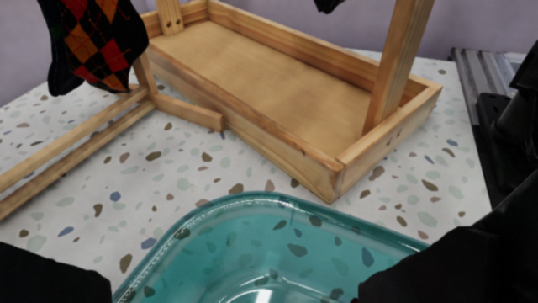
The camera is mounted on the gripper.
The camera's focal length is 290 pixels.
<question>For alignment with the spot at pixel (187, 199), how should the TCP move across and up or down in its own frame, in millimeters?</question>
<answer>The gripper should go 81mm left and 50mm down.</answer>
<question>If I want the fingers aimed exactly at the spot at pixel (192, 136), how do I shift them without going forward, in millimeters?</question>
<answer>That's 96mm left and 10mm up.</answer>
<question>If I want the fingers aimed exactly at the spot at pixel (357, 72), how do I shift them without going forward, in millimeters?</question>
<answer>That's 156mm right and 105mm up.</answer>
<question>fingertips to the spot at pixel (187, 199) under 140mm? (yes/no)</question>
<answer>No.</answer>
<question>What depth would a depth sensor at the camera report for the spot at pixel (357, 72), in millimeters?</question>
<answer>About 478mm from the camera.</answer>
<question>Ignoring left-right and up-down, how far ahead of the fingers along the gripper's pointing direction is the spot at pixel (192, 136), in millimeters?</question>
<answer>Roughly 321mm.</answer>
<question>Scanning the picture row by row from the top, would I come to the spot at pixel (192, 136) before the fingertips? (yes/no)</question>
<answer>Yes.</answer>
